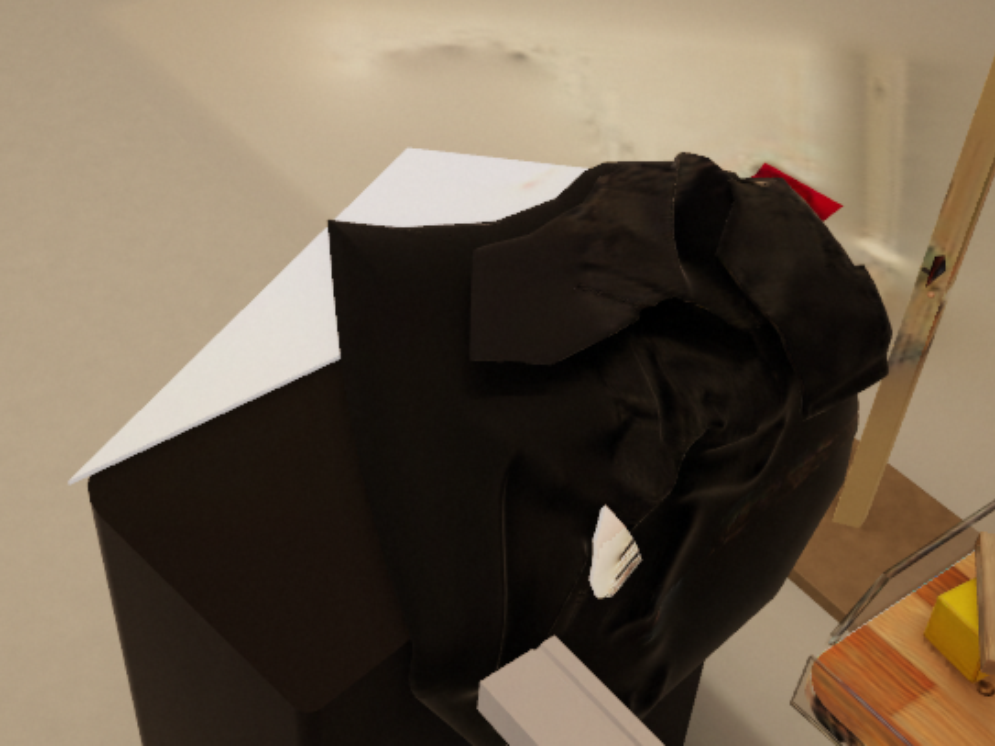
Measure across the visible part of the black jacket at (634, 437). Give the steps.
True span ≈ 34.9 cm
Endpoints: (579, 175), (685, 676)
Apparent span = √((685 − 579)² + (676 − 175)²) = 512 px
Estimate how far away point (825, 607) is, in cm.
127.7
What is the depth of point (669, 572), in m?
0.784
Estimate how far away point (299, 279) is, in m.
0.891
